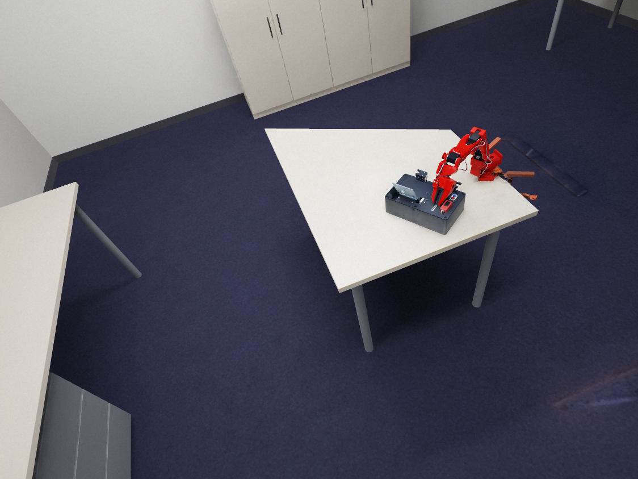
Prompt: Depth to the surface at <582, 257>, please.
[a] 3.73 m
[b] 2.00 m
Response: b

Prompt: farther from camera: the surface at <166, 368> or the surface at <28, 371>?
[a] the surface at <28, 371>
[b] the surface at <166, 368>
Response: b

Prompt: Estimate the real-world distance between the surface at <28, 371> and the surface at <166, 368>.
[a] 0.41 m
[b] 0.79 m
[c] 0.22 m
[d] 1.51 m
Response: b

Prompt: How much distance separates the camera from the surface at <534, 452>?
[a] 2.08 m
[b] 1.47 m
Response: b

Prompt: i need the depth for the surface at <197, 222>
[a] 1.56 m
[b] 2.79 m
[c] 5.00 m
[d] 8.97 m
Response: b

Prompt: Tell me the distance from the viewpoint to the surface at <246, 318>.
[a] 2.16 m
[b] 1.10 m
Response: a

